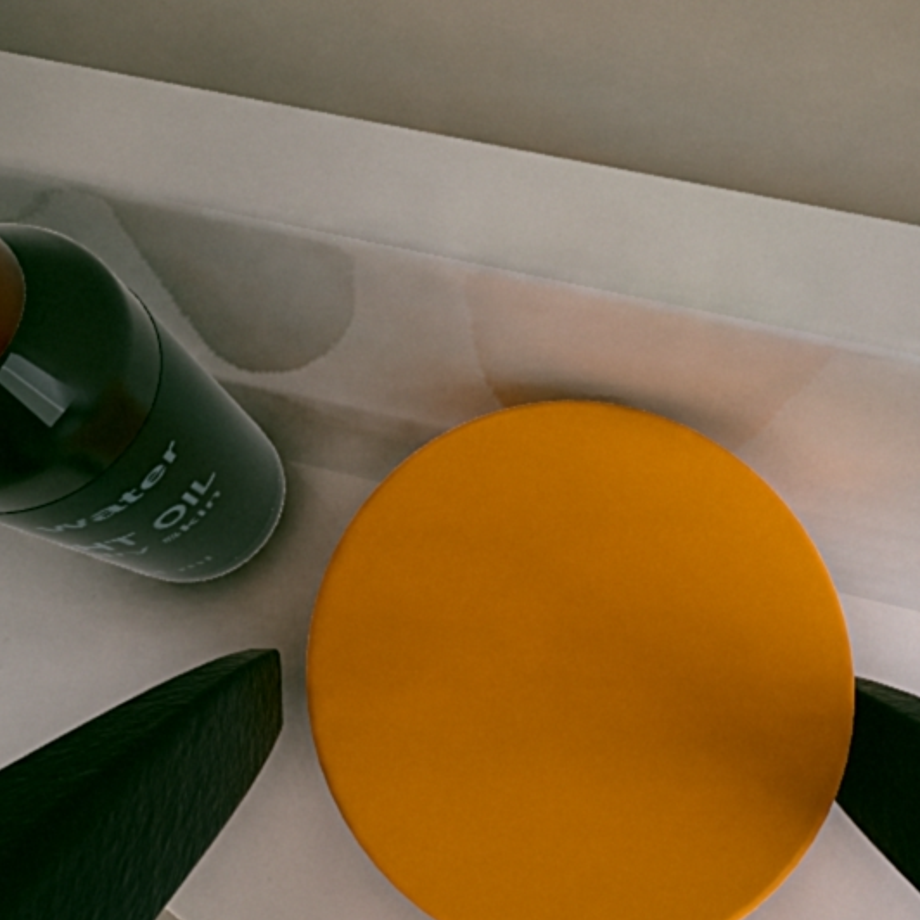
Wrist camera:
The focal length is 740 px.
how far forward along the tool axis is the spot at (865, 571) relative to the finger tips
0.027 meters.
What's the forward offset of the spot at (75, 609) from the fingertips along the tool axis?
0.028 meters.
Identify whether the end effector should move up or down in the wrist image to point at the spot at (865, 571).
Up.
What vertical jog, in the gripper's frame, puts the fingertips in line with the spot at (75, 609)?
Up by 0.005 meters.
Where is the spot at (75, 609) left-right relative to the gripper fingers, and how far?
Left by 0.089 meters.
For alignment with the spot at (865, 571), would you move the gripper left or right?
Right.
